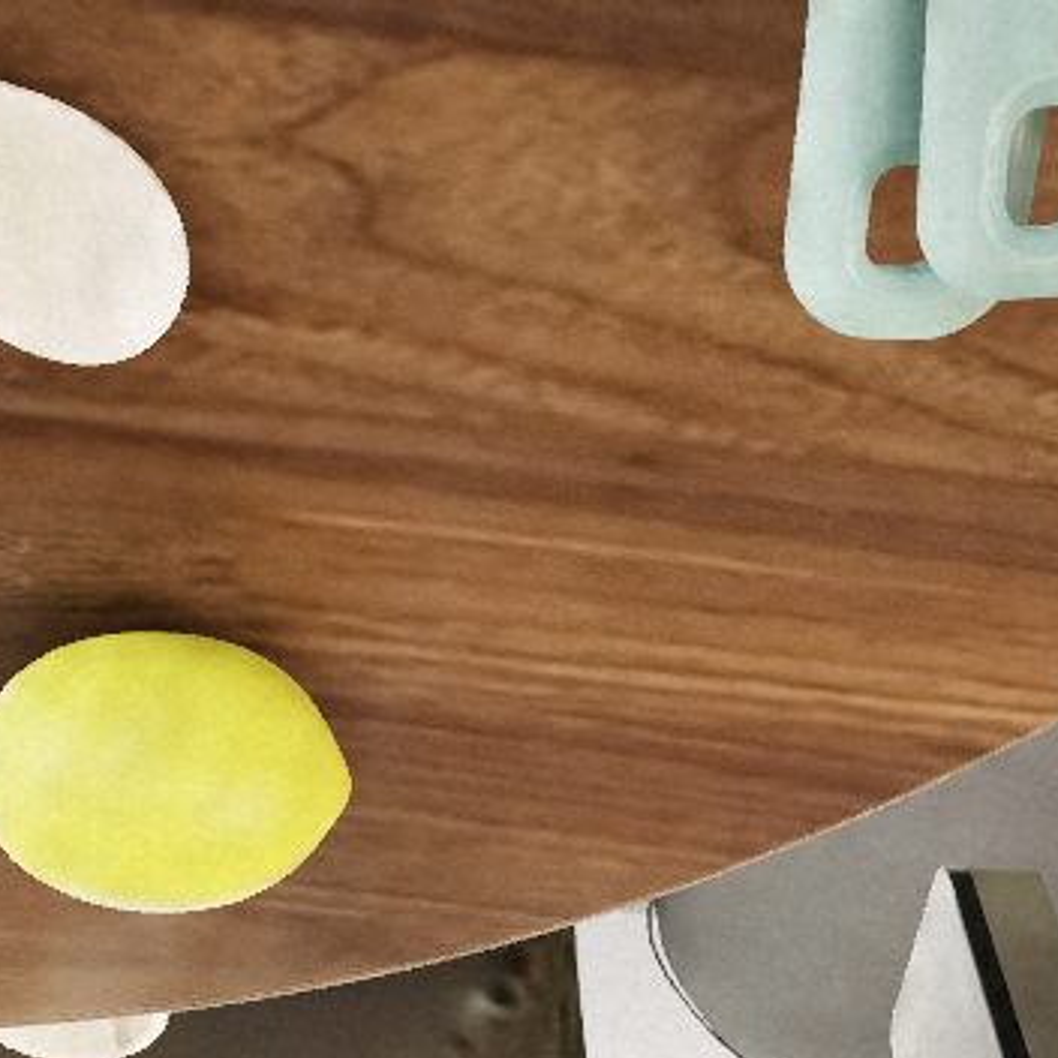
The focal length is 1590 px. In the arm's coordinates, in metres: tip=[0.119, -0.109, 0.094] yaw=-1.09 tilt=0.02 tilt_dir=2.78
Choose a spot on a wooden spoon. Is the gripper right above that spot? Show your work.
Wooden spoon: pixel (106, 247)
Going straight down, the gripper lands at: (431, 168)
Offset right in the picture ≈ -0.046 m
Offset up in the picture ≈ -0.010 m
Picture right, in the arm's axes = (cos(yaw), sin(yaw)) = (cos(-1.09), sin(-1.09)) = (0.462, -0.887)
Picture up, in the arm's axes = (-sin(yaw), cos(yaw)) = (0.887, 0.462)
Move = offset right × picture right + offset up × picture up = -0.046 × (0.462, -0.887) + (-0.010) × (0.887, 0.462) = (-0.030, 0.036) m
Target = tip + move = (0.119, -0.109) + (-0.030, 0.036) = (0.089, -0.073) m
Distance to move = √((-0.030)² + 0.036²) = 0.047 m
Lined up (within 0.02 m)? 0.047 ≥ 0.02, so no
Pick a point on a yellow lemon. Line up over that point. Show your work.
Yellow lemon: pixel (256, 767)
Going straight down, the gripper lands at: (431, 168)
Offset right in the picture ≈ -0.027 m
Offset up in the picture ≈ -0.086 m
Picture right, in the arm's axes = (cos(yaw), sin(yaw)) = (cos(-1.09), sin(-1.09)) = (0.462, -0.887)
Picture up, in the arm's axes = (-sin(yaw), cos(yaw)) = (0.887, 0.462)
Move = offset right × picture right + offset up × picture up = -0.027 × (0.462, -0.887) + (-0.086) × (0.887, 0.462) = (-0.089, -0.016) m
Target = tip + move = (0.119, -0.109) + (-0.089, -0.016) = (0.030, -0.125) m
Distance to move = √((-0.089)² + (-0.016)²) = 0.090 m
Lined up already (within 0.02 m)? 0.090 ≥ 0.02, so no
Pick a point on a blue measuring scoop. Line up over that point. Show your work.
Blue measuring scoop: pixel (960, 214)
Going straight down, the gripper lands at: (431, 168)
Offset right in the picture ≈ 0.048 m
Offset up in the picture ≈ 0.036 m (measured in the arm's xy plane; from this camera angle, the point appears below the landing spot)
Picture right, in the arm's axes = (cos(yaw), sin(yaw)) = (cos(-1.09), sin(-1.09)) = (0.462, -0.887)
Picture up, in the arm's axes = (-sin(yaw), cos(yaw)) = (0.887, 0.462)
Move = offset right × picture right + offset up × picture up = 0.048 × (0.462, -0.887) + 0.036 × (0.887, 0.462) = (0.054, -0.026) m
Target = tip + move = (0.119, -0.109) + (0.054, -0.026) = (0.173, -0.135) m
Distance to move = √(0.054² + (-0.026)²) = 0.060 m
Lined up already (within 0.02 m)? 0.060 ≥ 0.02, so no
